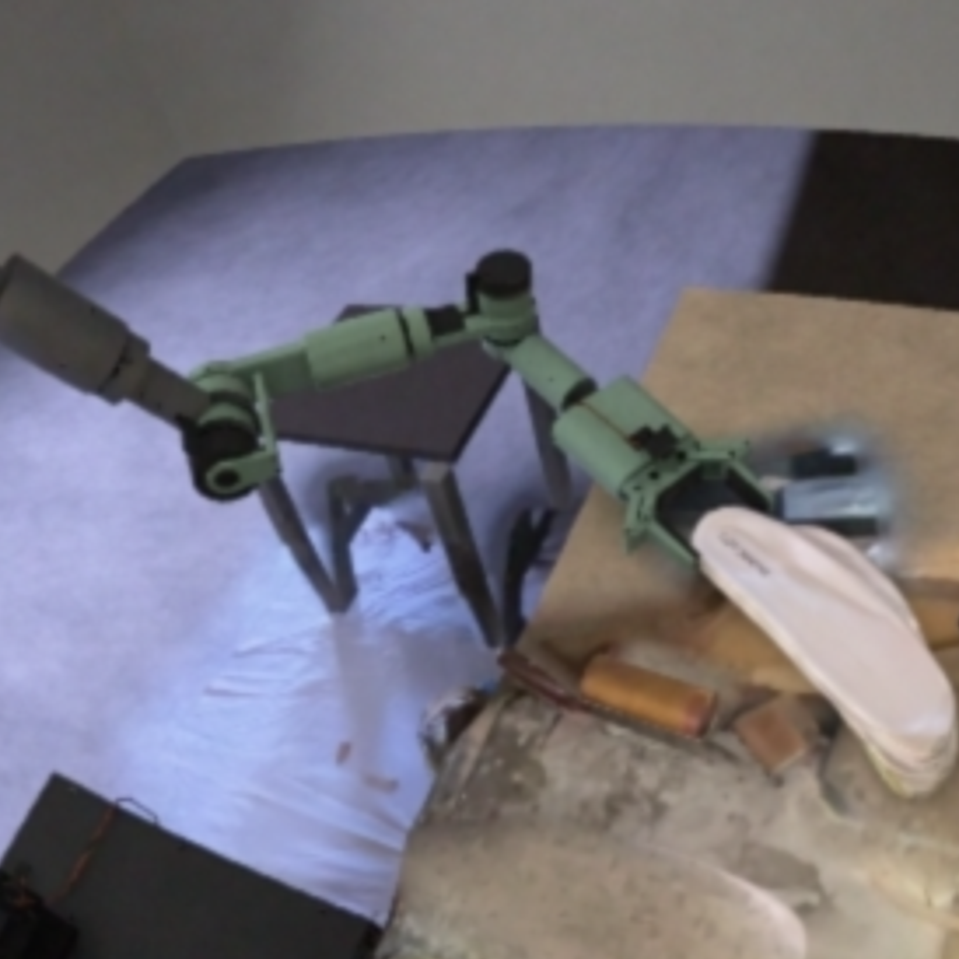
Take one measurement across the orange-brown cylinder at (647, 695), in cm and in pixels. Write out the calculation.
True size ≈ 11.2 cm
Edges: (584, 674), (717, 719)
Size in pixels = √((717 − 584)² + (719 − 674)²) = 140 px
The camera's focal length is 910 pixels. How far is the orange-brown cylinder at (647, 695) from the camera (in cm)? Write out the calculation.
Depth = focal length × true size / size in pixels = 910 × 11.2 / 140 = 72.8 cm
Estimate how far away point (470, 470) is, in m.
1.956
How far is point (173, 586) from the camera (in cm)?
191.1
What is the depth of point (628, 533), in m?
0.773
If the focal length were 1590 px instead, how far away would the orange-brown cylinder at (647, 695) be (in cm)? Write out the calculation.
Depth = focal length × true size / size in pixels = 1590 × 11.2 / 140 = 127.2 cm
